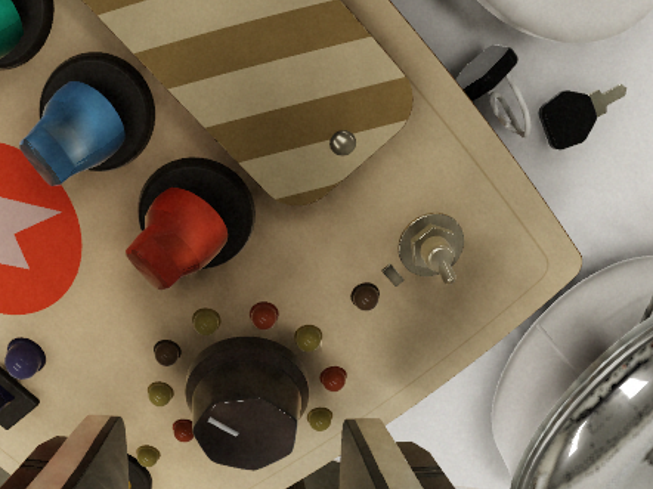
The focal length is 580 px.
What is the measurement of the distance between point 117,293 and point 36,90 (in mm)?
45

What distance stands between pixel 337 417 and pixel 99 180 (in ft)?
0.249

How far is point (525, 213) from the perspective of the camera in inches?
4.61

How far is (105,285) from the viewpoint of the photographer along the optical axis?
0.113 metres

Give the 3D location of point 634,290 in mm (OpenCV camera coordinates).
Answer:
(84, 15, 143)

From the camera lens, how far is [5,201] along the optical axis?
10.3 cm

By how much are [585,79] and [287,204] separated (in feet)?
0.293

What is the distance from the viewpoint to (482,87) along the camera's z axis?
0.378 feet

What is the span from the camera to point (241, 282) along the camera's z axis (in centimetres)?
11.6

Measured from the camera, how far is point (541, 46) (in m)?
0.132

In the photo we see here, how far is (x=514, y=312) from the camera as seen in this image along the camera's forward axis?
0.127 m

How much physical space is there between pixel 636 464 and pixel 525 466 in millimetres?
29

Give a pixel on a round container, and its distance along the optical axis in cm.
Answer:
(544, 390), 14.4 cm

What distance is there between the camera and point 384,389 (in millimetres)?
131

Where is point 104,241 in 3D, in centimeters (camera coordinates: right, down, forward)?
(-4.4, 0.0, 10.9)
